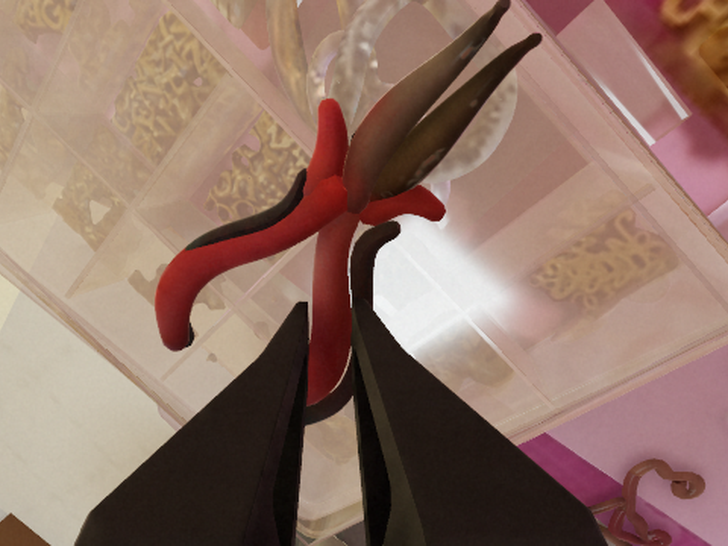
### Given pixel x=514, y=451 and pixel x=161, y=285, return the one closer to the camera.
It's pixel x=514, y=451.

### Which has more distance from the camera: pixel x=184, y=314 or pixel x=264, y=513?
Pixel x=184, y=314 sits farther back.

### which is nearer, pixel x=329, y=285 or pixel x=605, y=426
Pixel x=329, y=285 is closest.

